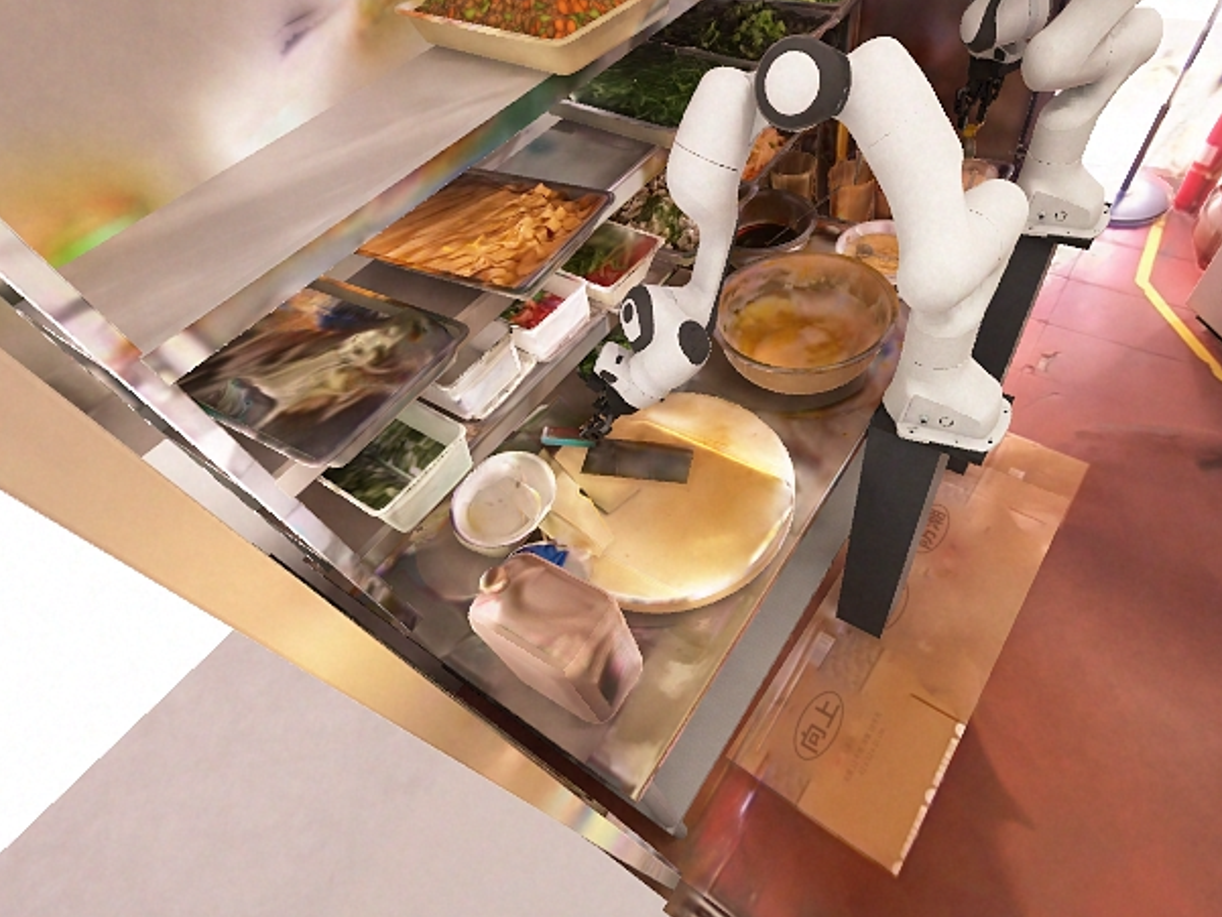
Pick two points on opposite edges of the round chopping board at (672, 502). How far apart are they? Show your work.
True span ≈ 37.2 cm
Opposite edges: (603, 521), (792, 471)
Span in the image = √((792 - 603)² + (521 - 471)²) = 196 px
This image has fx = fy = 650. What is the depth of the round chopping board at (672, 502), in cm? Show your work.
Depth = focal length · true span / span in the image = 650 · 37.2 / 196 = 123.4 cm
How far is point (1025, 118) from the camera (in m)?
1.664
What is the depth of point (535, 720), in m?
1.066
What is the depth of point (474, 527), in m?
1.219
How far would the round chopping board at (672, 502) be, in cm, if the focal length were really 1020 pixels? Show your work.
Depth = focal length · true span / span in the image = 1020 · 37.2 / 196 = 193.6 cm
